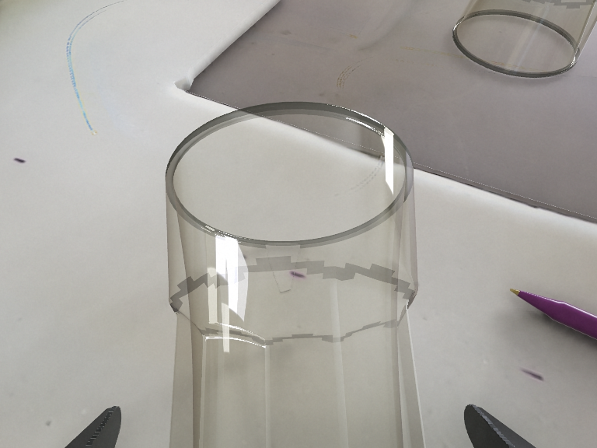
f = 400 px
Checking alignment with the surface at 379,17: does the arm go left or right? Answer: right
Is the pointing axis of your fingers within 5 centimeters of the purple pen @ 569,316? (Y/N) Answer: N
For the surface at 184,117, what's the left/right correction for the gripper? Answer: 0.054 meters left
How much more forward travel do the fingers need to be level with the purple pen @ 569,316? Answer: 0.051 meters
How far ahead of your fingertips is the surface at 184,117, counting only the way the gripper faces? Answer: 0.157 meters
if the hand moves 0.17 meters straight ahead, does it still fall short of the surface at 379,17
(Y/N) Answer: Y
